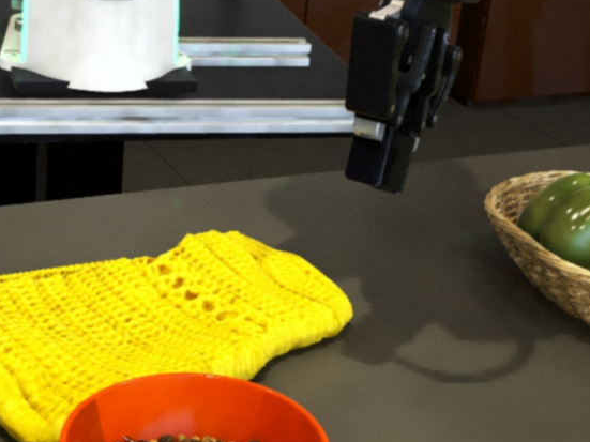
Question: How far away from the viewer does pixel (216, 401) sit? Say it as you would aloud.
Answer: Seven hundred sixty-nine millimetres.

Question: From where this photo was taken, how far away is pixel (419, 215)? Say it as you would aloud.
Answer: One thousand one hundred thirty-nine millimetres.

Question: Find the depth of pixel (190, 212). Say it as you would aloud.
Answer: One thousand ninety-seven millimetres.

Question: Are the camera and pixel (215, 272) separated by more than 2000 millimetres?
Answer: No.

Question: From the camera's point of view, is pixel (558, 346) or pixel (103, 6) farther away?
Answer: Pixel (103, 6).

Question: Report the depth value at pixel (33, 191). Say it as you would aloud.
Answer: Two thousand two hundred thirty-four millimetres.

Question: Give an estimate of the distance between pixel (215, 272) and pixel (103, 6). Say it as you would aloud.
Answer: Three hundred ninety-four millimetres.

